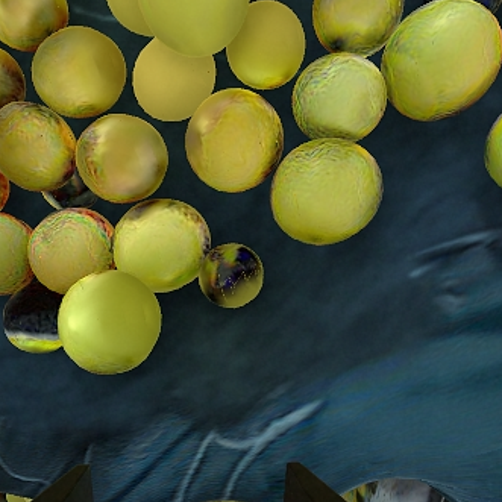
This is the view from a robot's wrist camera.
The fruit located at column 122, row 319 is approximately 34 mm in width.
